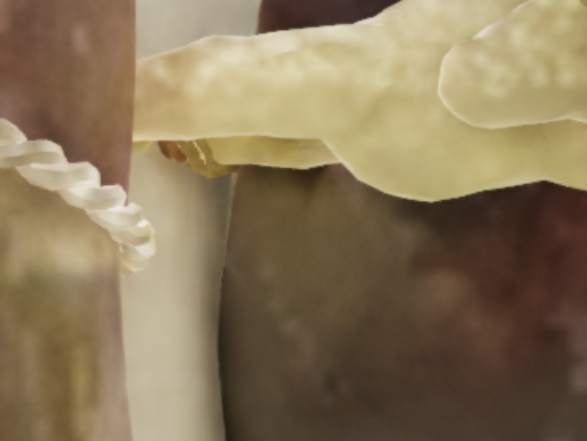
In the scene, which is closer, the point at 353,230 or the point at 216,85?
the point at 216,85

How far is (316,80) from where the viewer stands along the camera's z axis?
0.156 metres

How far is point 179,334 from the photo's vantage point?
0.746 feet

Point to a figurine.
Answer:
(547, 64)

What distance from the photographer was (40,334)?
0.124 m

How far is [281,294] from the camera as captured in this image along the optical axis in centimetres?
21.1

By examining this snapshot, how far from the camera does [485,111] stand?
4.73 inches

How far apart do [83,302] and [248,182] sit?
0.091 metres

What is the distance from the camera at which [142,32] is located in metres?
0.225

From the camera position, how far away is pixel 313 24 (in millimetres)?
214

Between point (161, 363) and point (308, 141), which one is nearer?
point (308, 141)

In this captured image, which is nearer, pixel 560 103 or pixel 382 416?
pixel 560 103

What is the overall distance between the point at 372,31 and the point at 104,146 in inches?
2.09

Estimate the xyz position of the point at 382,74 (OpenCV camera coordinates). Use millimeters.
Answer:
(16, -26, 152)

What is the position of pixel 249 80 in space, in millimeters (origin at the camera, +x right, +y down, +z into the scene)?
(-9, -27, 164)

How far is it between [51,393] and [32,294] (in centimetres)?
1.5

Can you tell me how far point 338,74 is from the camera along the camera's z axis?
15.4 cm

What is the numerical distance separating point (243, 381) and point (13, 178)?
0.115 meters
